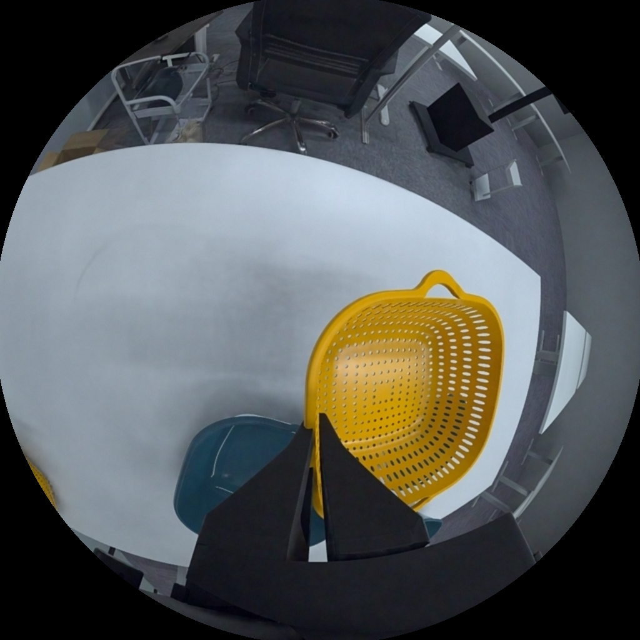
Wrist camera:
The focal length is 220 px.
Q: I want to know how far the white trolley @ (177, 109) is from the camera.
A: 464 millimeters
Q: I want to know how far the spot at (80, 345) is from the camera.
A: 170 millimeters
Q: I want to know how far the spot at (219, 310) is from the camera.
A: 230 millimeters
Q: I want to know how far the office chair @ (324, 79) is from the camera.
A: 561 millimeters
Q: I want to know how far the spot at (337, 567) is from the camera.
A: 22 millimeters
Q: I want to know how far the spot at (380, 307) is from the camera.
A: 106 millimeters
